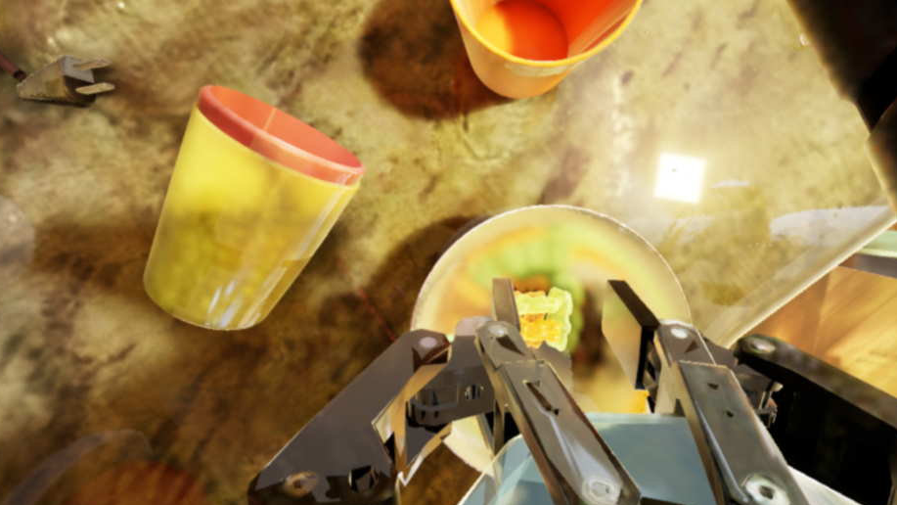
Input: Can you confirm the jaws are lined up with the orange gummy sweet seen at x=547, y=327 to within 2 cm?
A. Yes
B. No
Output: B
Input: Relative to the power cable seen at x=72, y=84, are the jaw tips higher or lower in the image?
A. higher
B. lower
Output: B
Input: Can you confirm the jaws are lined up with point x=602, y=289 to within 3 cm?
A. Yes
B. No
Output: B
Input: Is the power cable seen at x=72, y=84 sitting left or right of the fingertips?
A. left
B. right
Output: A
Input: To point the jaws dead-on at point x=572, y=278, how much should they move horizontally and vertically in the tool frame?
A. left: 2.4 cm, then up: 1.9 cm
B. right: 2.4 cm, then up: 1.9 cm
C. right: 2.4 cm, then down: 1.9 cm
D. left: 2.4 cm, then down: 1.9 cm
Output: C
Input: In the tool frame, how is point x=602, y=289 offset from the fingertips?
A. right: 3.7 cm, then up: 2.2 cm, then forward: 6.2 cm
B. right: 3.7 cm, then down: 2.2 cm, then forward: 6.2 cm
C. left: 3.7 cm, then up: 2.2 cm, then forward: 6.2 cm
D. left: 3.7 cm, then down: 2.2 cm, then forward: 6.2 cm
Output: B
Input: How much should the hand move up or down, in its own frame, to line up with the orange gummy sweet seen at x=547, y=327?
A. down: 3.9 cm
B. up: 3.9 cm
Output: A
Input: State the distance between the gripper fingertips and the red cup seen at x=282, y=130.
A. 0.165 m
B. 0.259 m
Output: A
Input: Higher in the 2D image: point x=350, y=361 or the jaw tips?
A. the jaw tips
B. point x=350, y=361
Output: A
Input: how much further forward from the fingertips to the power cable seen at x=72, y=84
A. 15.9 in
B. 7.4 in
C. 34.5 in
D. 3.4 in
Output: D
